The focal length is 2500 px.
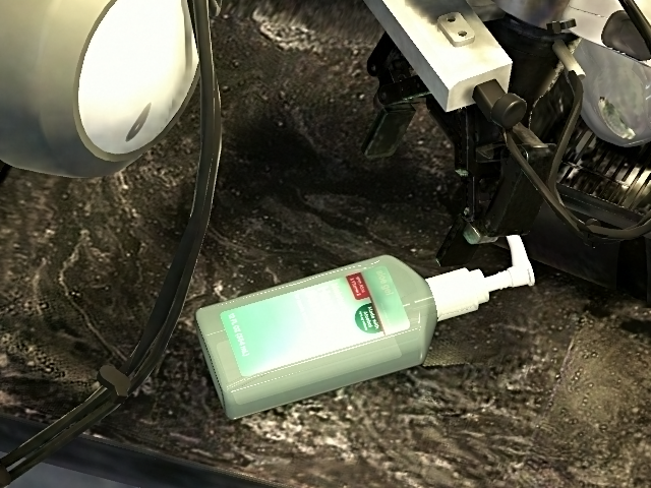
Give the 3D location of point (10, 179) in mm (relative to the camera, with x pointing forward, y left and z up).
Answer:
(1672, 211, 43)

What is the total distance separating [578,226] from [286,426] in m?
0.338

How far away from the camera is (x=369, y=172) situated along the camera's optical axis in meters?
1.652

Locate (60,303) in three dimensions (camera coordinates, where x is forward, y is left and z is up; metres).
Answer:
(1.599, 0.170, -0.038)

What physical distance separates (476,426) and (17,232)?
342 millimetres

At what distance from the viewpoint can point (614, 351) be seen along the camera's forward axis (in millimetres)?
1541

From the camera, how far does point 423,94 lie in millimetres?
1431

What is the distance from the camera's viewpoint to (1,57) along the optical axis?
87.5cm

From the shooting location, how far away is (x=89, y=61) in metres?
0.876

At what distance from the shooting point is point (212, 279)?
1.603 meters

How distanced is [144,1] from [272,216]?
75.2cm

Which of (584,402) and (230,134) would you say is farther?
(230,134)

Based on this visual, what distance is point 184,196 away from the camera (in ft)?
5.415

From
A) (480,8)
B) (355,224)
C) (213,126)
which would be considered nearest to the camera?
(213,126)

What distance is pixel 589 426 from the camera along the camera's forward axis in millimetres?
1506

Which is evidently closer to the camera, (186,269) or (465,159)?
(186,269)

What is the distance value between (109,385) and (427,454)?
1.817 ft
